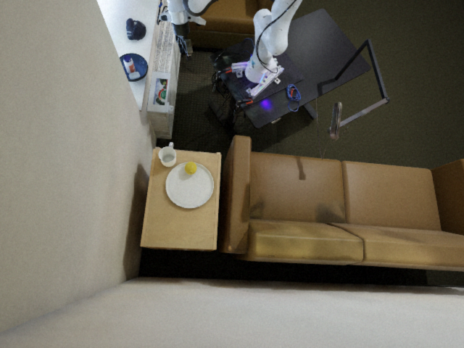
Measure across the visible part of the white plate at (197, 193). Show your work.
Real span ~ 26.8 cm
Edge pixels: (165, 185), (213, 185)
Span in the image = 213 - 165 = 48 px
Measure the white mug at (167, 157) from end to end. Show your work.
Real span ~ 11.0 cm
Edge pixels: (165, 147), (170, 166)
Span in the image = sqrt((170 - 165)**2 + (166 - 147)**2) = 20 px
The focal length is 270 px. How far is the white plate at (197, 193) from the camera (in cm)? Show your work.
Distance = focal length * real span / span in the image = 270 * 26.8 / 48 = 150.8 cm
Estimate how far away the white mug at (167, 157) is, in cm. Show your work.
Distance = focal length * real span / span in the image = 270 * 11.0 / 20 = 148.5 cm
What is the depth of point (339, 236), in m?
1.433
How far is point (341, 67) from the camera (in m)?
1.892
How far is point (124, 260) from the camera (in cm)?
148.7
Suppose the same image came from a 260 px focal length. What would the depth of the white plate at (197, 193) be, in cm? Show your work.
Distance = focal length * real span / span in the image = 260 * 26.8 / 48 = 145.2 cm
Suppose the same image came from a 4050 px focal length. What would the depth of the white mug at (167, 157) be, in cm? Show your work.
Distance = focal length * real span / span in the image = 4050 * 11.0 / 20 = 2227.5 cm
